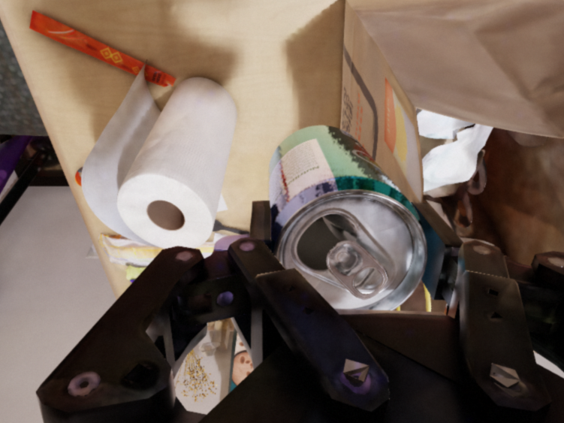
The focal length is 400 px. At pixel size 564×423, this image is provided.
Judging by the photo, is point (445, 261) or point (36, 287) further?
point (36, 287)

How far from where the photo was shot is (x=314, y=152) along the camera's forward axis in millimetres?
172

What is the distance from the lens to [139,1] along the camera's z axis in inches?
22.05

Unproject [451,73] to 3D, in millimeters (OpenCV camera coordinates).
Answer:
(142, -116, 346)

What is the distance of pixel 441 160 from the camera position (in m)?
0.49

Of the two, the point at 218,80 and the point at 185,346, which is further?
the point at 218,80

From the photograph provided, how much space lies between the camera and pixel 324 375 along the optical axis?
0.07 metres

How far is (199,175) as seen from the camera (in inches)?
17.73

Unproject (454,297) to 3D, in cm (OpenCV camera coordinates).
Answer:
(4.7, 2.3, 11.3)

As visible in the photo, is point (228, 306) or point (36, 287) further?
point (36, 287)

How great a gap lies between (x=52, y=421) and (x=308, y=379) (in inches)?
1.83

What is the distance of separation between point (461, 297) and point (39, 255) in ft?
4.91

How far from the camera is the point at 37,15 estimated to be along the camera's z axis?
563 mm

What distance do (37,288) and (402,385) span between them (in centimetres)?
138.4

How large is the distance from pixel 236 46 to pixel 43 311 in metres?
0.99

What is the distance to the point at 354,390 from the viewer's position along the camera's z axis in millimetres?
68

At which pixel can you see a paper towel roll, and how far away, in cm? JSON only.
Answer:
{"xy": [157, 188], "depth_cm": 42.4}

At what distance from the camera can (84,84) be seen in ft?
2.09
